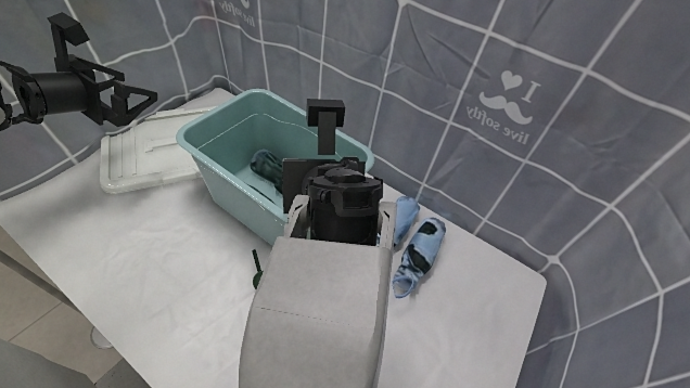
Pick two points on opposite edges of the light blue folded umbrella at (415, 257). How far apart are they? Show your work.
Real size ≈ 5.9 cm
Opposite edges: (403, 251), (431, 265)
Apparent size = sqrt((431 - 403)^2 + (265 - 251)^2) = 31 px
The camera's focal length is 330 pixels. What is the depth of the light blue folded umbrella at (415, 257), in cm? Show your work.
Depth = focal length * real size / apparent size = 330 * 5.9 / 31 = 62.8 cm
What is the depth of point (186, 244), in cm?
65.6
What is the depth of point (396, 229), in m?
0.664
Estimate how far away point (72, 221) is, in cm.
66.3
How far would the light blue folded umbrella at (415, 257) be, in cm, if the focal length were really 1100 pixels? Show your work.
Depth = focal length * real size / apparent size = 1100 * 5.9 / 31 = 209.4 cm
